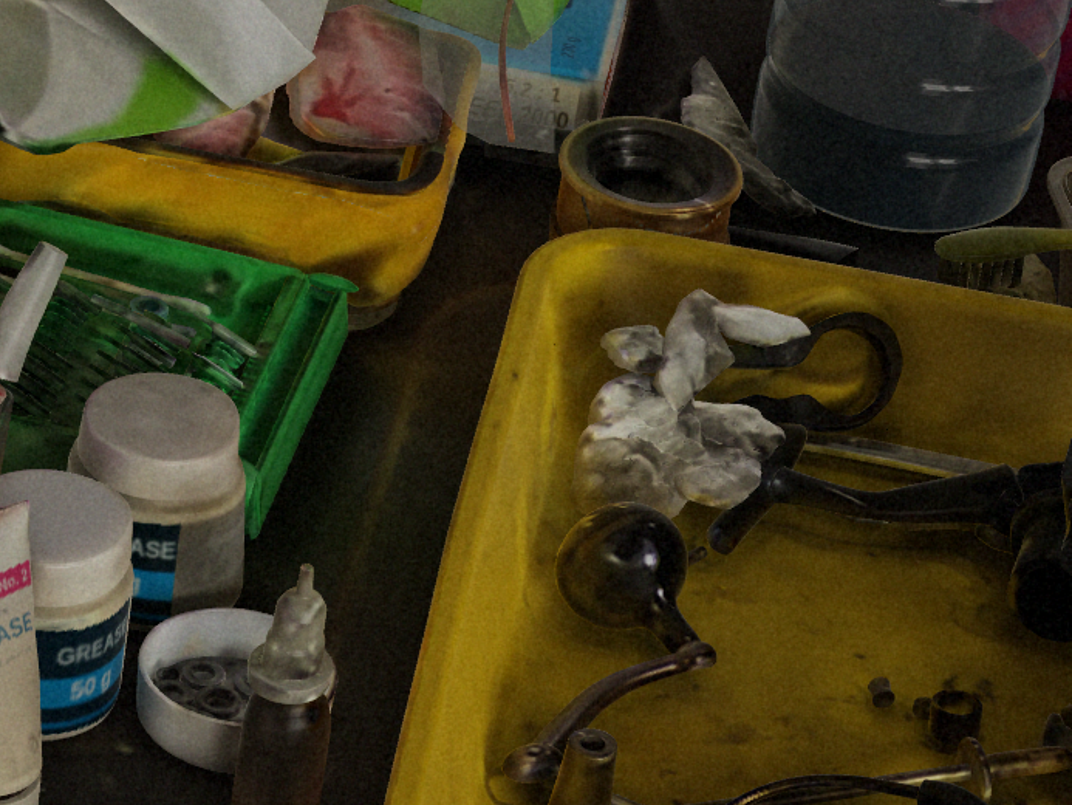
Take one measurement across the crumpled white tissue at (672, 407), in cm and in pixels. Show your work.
Physical size ≈ 5.2 cm
Opposite edges: (598, 391), (783, 433)
Size in pixels = √((783 − 598)² + (433 − 391)²) = 190 px
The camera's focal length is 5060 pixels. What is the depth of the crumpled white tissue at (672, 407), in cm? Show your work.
Distance = focal length × physical size / size in pixels = 5060 × 5.2 / 190 = 138.5 cm
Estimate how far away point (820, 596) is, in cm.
135.3
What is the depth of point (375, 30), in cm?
146.2
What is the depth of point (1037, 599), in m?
1.344
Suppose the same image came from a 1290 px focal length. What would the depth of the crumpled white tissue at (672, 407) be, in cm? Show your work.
Distance = focal length × physical size / size in pixels = 1290 × 5.2 / 190 = 35.3 cm
